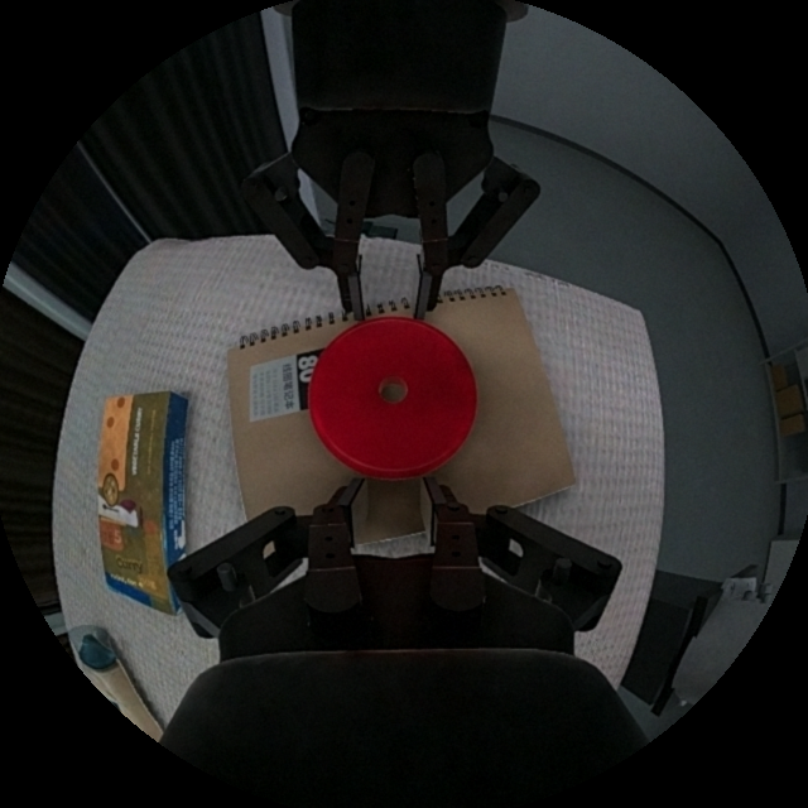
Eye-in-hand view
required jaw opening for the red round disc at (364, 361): 94 mm
